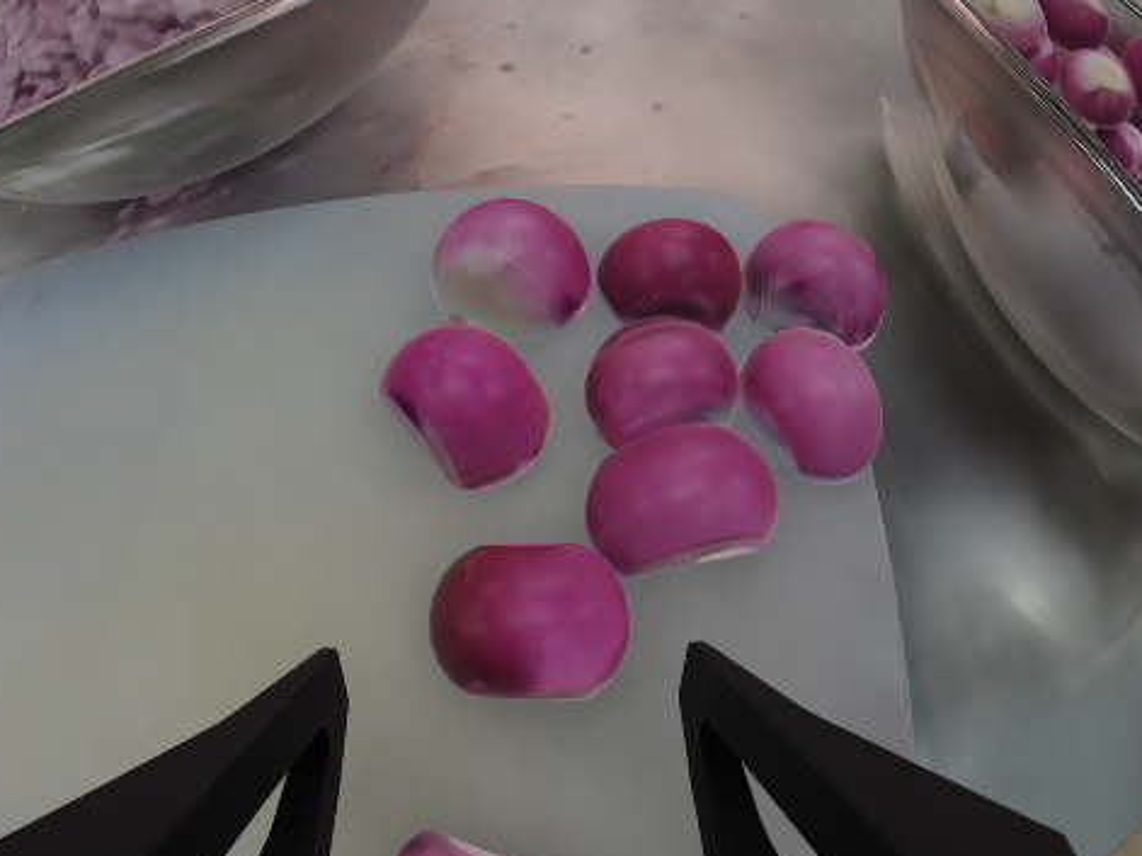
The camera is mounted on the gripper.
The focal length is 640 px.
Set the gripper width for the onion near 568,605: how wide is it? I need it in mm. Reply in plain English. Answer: The onion near 568,605: about 48 millimetres.
